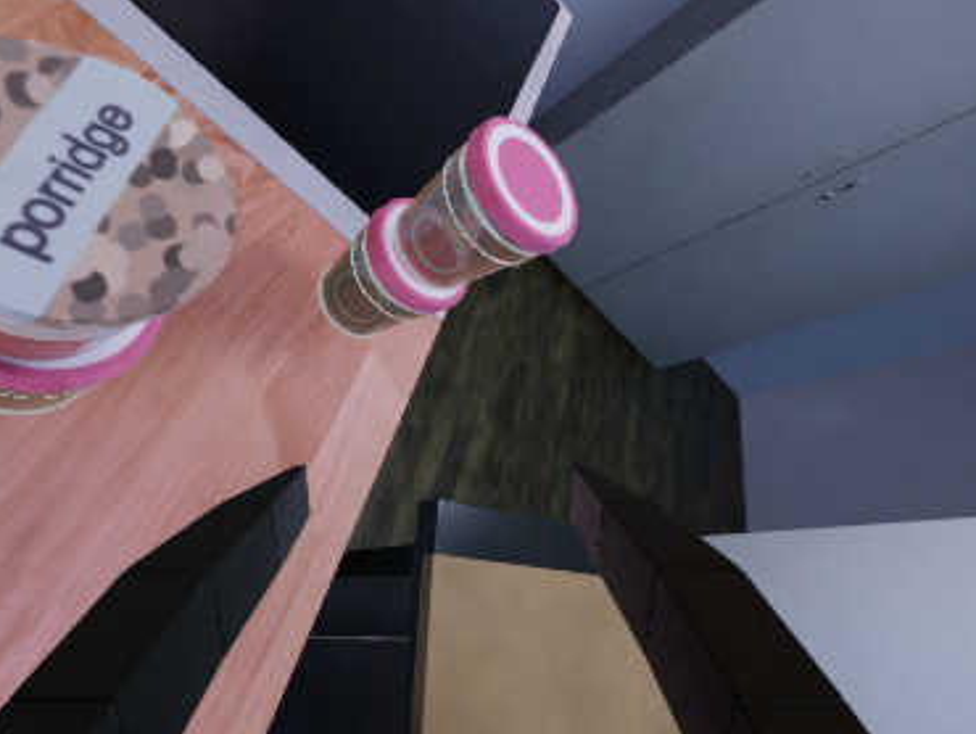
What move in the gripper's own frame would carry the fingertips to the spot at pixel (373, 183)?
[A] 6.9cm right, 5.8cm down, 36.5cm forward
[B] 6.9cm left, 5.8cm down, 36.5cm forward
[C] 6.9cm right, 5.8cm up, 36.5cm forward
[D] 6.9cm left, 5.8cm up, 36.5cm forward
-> D
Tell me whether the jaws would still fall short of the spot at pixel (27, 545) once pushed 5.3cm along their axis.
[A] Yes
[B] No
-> A
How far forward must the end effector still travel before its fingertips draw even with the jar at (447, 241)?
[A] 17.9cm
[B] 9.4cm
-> A
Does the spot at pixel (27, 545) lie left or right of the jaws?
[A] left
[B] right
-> A
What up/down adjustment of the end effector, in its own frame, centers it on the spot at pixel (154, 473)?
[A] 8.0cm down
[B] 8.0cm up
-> A
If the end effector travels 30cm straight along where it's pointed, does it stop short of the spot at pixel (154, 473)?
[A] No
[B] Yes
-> A
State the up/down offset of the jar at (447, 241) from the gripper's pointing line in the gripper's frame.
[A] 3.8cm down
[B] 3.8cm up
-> B
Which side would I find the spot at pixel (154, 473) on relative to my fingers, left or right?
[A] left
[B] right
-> A
